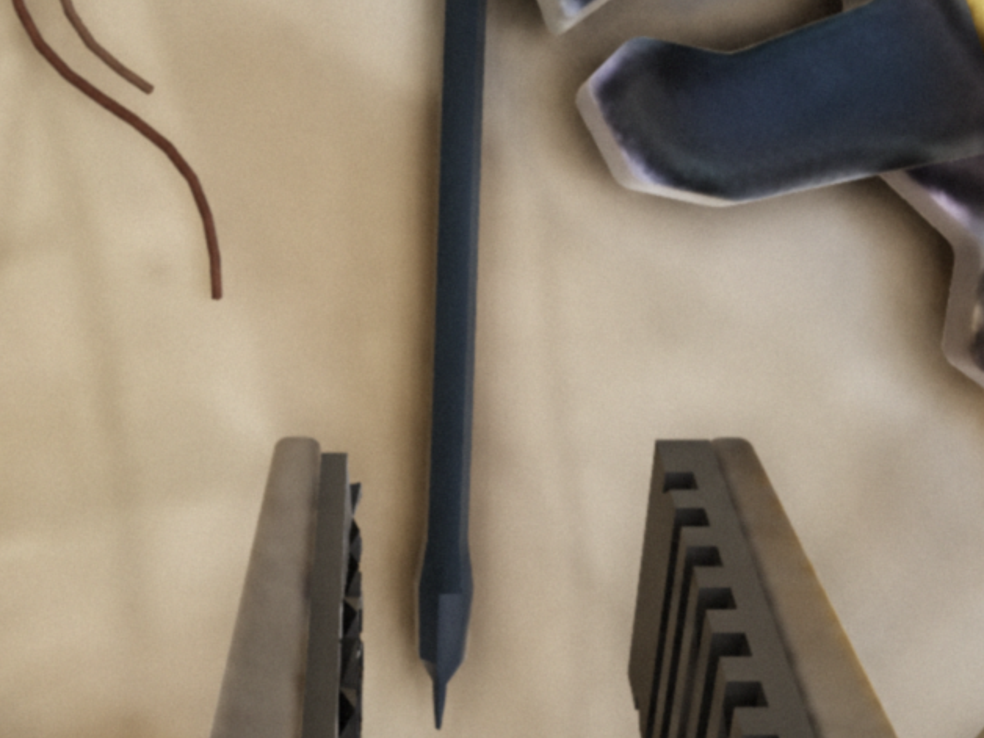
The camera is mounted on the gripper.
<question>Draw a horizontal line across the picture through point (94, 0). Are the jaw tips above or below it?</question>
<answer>below</answer>
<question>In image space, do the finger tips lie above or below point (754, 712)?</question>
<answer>above</answer>
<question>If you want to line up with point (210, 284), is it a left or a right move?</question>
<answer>left</answer>
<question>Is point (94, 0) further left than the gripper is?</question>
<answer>yes</answer>
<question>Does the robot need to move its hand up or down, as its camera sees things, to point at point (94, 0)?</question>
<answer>up</answer>
